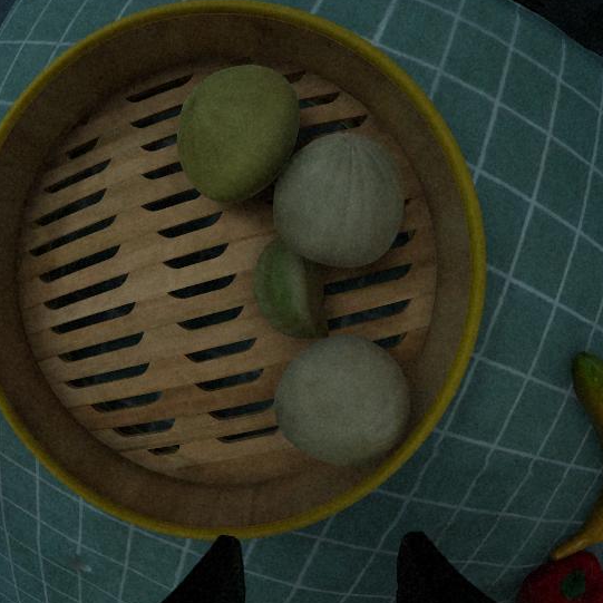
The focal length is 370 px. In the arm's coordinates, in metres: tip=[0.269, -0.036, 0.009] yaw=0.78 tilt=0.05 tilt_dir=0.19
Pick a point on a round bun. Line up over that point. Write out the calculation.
Round bun: at (360, 400)
Spot straight below the gripper: (315, 443)
Gap right in the image ≈ 0.014 m
Gap up in the image ≈ 0.038 m
Image right, in the arm's axes = (cos(yaw), sin(yaw)) = (cos(0.78), sin(0.78)) = (0.711, 0.703)
Image up, in the arm's axes = (-sin(yaw), cos(yaw)) = (-0.703, 0.711)
Move = gap right × image right + gap up × image up = 0.014 × (0.711, 0.703) + 0.038 × (-0.703, 0.711) = (-0.017, 0.037) m
Goal = tip + move = (0.269, -0.036) + (-0.017, 0.037) = (0.252, 0.001) m
Distance to move = √((-0.017)² + 0.037²) = 0.041 m
Lined up to begin with (within 0.02 m)? 0.041 ≥ 0.02, so no
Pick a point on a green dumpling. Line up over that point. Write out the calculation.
Green dumpling: at (285, 274)
Spot straight below the gripper: (315, 443)
Gap right in the image ≈ -0.011 m
Gap up in the image ≈ 0.078 m
Image right, in the arm's axes = (cos(yaw), sin(yaw)) = (cos(0.78), sin(0.78)) = (0.711, 0.703)
Image up, in the arm's axes = (-sin(yaw), cos(yaw)) = (-0.703, 0.711)
Move = gap right × image right + gap up × image up = -0.011 × (0.711, 0.703) + 0.078 × (-0.703, 0.711) = (-0.063, 0.048) m
Goal = tip + move = (0.269, -0.036) + (-0.063, 0.048) = (0.206, 0.012) m
Distance to move = √((-0.063)² + 0.048²) = 0.079 m
Lined up to begin with (within 0.02 m)? 0.079 ≥ 0.02, so no
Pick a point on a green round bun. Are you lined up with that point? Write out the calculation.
Green round bun: at (255, 133)
Spot straight below the gripper: (315, 443)
Gap right in the image ≈ -0.020 m
Gap up in the image ≈ 0.124 m
Image right, in the arm's axes = (cos(yaw), sin(yaw)) = (cos(0.78), sin(0.78)) = (0.711, 0.703)
Image up, in the arm's axes = (-sin(yaw), cos(yaw)) = (-0.703, 0.711)
Move = gap right × image right + gap up × image up = -0.020 × (0.711, 0.703) + 0.124 × (-0.703, 0.711) = (-0.101, 0.074) m
Goal = tip + move = (0.269, -0.036) + (-0.101, 0.074) = (0.168, 0.038) m
Distance to move = √((-0.101)² + 0.074²) = 0.125 m
Lined up (within 0.02 m)? 0.125 ≥ 0.02, so no
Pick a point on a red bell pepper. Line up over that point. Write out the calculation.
Red bell pepper: at (561, 586)
Spot straight below the gripper: (315, 443)
Gap right in the image ≈ 0.183 m
Gap up in the image ≈ -0.147 m
Image right, in the arm's axes = (cos(yaw), sin(yaw)) = (cos(0.78), sin(0.78)) = (0.711, 0.703)
Image up, in the arm's axes = (-sin(yaw), cos(yaw)) = (-0.703, 0.711)
Move = gap right × image right + gap up × image up = 0.183 × (0.711, 0.703) + (-0.147) × (-0.703, 0.711) = (0.233, 0.024) m
Goal = tip + move = (0.269, -0.036) + (0.233, 0.024) = (0.502, -0.012) m
Distance to move = √(0.233² + 0.024²) = 0.234 m
Lined up to begin with (within 0.02 m)? 0.234 ≥ 0.02, so no
